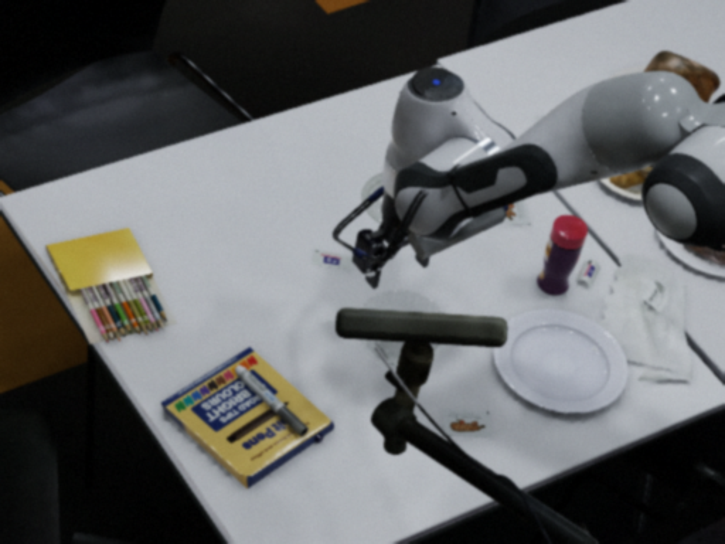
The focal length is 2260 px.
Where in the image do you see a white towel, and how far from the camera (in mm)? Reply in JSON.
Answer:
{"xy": [666, 344], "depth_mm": 3183}

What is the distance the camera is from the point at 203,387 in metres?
2.975

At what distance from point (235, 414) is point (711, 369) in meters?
0.702

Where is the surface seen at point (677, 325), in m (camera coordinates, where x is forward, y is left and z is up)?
(3.214, -0.447, -0.075)

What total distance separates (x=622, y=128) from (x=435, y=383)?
26.29 inches

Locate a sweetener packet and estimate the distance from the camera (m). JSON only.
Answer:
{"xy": [659, 298], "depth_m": 3.244}

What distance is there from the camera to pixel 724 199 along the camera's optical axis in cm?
241.9

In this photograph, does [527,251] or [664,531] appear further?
[527,251]

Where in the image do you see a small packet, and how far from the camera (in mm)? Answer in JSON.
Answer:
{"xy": [470, 422], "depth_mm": 3028}

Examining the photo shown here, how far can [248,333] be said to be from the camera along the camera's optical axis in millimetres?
3080

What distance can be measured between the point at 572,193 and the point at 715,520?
0.622 meters

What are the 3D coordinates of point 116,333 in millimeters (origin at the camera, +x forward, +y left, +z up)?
(3031, 329, -82)

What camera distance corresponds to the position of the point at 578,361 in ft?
10.298

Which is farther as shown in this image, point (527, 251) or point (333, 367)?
point (527, 251)

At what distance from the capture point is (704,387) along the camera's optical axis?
10.321ft

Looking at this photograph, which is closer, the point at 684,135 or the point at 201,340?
the point at 684,135

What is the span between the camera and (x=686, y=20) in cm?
371.4

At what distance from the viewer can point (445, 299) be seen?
318.4 centimetres

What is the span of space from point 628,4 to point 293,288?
0.903 metres

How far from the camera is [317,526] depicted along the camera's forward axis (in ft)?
9.417

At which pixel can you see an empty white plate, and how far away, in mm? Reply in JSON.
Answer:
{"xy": [564, 364], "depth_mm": 3131}
